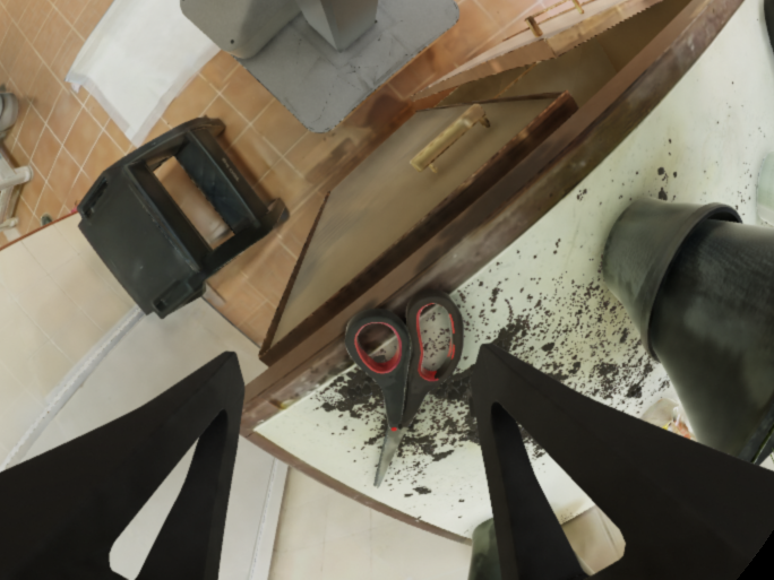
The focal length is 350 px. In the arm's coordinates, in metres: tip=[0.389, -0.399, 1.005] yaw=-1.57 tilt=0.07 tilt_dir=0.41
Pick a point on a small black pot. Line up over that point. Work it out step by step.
Small black pot: at (626, 257)
Spot straight below the gripper: (360, 140)
Gap right in the picture ~ 0.163 m
Gap up in the picture ~ -0.004 m
Picture right, in the arm's axes = (cos(yaw), sin(yaw)) = (cos(-1.57), sin(-1.57)) = (0.001, -1.000)
Picture up, in the arm's axes = (-sin(yaw), cos(yaw)) = (1.000, 0.001)
Move = gap right * picture right + gap up * picture up = 0.163 * (0.001, -1.000) + (-0.004) * (1.000, 0.001) = (-0.004, -0.163) m
Goal = tip + move = (0.389, -0.399) + (-0.004, -0.163) = (0.385, -0.562) m
Length of the move = sqrt((-0.004)**2 + (-0.163)**2) = 0.163 m
Lined up already (within 0.02 m)? 0.163 >= 0.02, so no
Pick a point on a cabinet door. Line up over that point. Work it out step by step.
Cabinet door: at (493, 61)
Spot straight below the gripper: (360, 140)
Gap right in the picture ~ 0.142 m
Gap up in the picture ~ 0.135 m
Picture right, in the arm's axes = (cos(yaw), sin(yaw)) = (cos(-1.57), sin(-1.57)) = (0.001, -1.000)
Picture up, in the arm's axes = (-sin(yaw), cos(yaw)) = (1.000, 0.001)
Move = gap right * picture right + gap up * picture up = 0.142 * (0.001, -1.000) + 0.135 * (1.000, 0.001) = (0.135, -0.142) m
Goal = tip + move = (0.389, -0.399) + (0.135, -0.142) = (0.524, -0.541) m
Length of the move = sqrt(0.135**2 + (-0.142)**2) = 0.196 m
Lined up already (within 0.02 m)? 0.196 >= 0.02, so no
